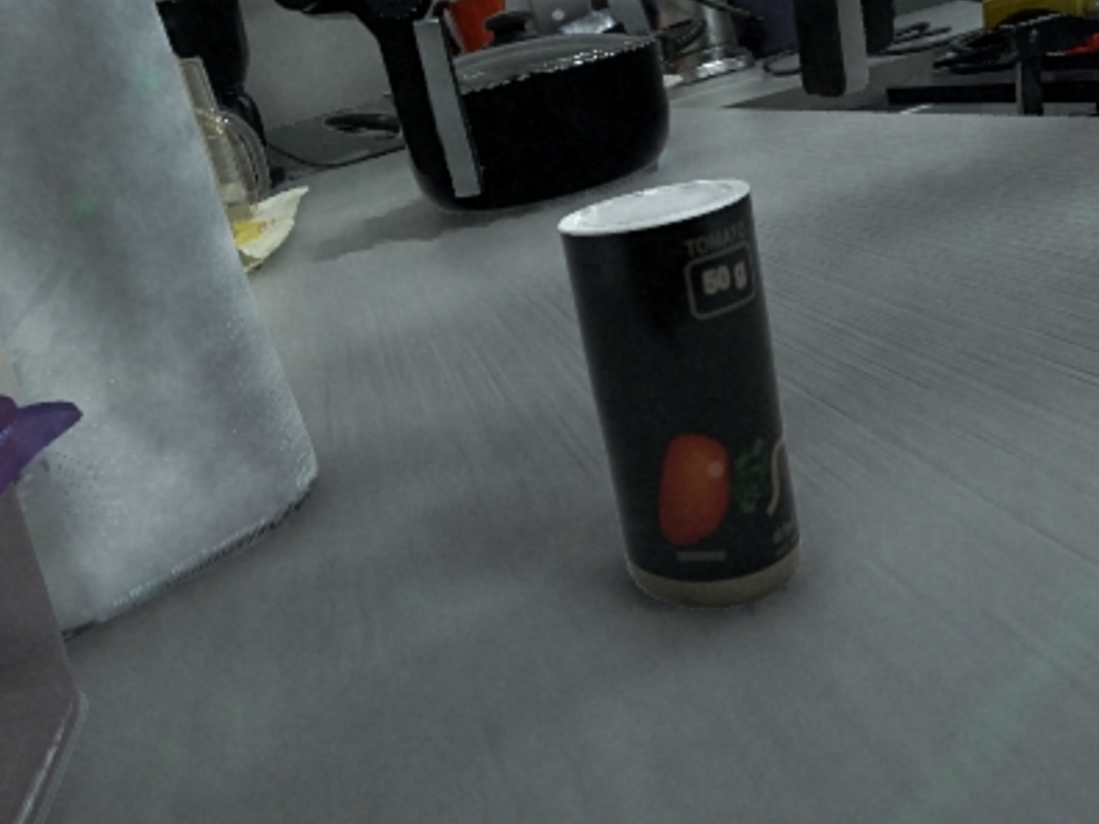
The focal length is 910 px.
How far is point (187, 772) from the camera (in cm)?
19.6
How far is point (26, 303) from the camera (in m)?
0.246
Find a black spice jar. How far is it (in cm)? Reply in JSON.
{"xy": [670, 314], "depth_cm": 18.1}
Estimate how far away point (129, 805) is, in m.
0.190
